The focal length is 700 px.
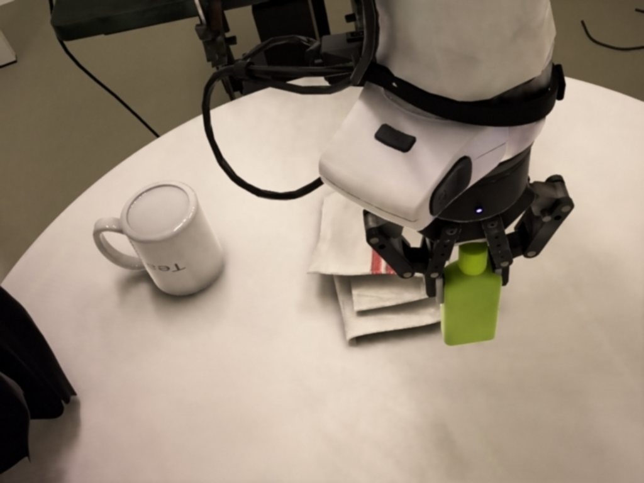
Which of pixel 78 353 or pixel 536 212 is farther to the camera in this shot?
pixel 78 353

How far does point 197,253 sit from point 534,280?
1.113 ft

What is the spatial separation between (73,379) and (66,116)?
5.532ft

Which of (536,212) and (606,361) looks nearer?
(536,212)

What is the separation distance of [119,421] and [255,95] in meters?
0.466

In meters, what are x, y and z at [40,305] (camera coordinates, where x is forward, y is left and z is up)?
(0.782, 0.313, -0.071)

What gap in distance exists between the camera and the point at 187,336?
72.3cm

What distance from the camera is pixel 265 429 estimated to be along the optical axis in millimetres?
645

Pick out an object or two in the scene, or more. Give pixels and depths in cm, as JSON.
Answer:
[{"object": "white mug", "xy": [158, 225], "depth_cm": 69.4}, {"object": "green bottle", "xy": [476, 297], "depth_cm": 50.8}]

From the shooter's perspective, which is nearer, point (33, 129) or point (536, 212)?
point (536, 212)

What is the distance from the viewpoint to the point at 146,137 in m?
2.085

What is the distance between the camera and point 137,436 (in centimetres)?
66.3

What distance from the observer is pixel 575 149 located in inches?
30.95

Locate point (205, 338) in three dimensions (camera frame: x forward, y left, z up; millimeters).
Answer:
(718, 119, -99)

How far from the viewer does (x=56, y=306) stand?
0.777 m

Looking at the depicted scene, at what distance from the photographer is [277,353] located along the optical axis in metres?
0.692

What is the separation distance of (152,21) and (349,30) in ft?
4.640

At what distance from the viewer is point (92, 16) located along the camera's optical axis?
35.62 inches
